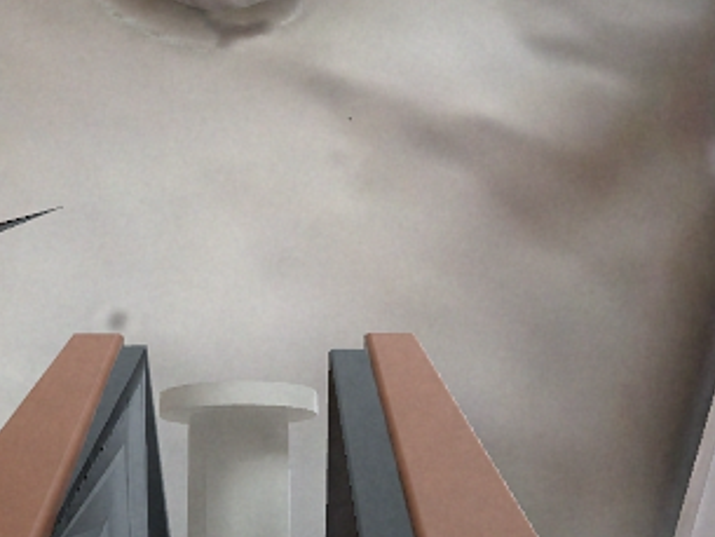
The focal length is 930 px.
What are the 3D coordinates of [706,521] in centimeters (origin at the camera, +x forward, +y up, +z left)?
(10.5, -2.7, -3.7)

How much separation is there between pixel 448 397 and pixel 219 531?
0.025 metres

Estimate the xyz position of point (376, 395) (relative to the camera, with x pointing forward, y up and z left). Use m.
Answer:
(0.069, -0.009, -0.001)

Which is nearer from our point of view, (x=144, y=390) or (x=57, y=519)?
(x=57, y=519)

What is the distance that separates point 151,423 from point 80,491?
0.068 ft

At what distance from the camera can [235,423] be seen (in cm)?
8.1

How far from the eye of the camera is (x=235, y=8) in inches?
5.38

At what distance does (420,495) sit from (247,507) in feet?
0.095

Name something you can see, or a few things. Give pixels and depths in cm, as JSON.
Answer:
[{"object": "plastic syringe", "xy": [223, 427], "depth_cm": 8.1}]

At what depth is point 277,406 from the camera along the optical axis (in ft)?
0.266

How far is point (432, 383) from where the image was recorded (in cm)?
6.9

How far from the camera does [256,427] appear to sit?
0.268ft

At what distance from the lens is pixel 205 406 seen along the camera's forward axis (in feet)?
0.262

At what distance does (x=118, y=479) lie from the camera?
2.30 inches

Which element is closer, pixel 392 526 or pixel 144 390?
pixel 392 526

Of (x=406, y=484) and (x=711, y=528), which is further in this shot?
(x=711, y=528)

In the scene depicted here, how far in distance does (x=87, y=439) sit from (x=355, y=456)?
0.018m

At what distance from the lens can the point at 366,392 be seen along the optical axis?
69mm
